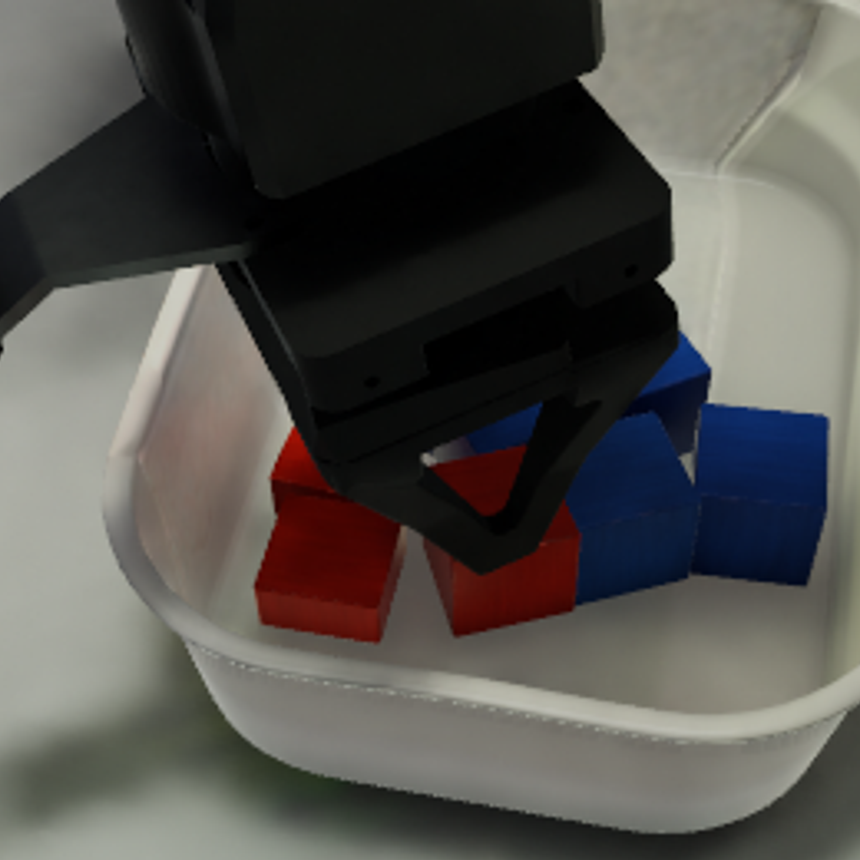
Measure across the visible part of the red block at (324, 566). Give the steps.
Actual size: about 3.3 cm
Edges: (264, 556), (396, 578)
Size in pixels = sqrt((396 - 264)^2 + (578 - 556)^2) = 134 px
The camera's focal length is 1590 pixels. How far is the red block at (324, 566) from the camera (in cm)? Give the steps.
Depth = focal length * actual size / size in pixels = 1590 * 3.3 / 134 = 39.2 cm
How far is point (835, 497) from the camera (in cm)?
41.3
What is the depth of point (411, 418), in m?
0.26
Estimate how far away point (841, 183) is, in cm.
47.5
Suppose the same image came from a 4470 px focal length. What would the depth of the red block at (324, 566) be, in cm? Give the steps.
Depth = focal length * actual size / size in pixels = 4470 * 3.3 / 134 = 110.1 cm
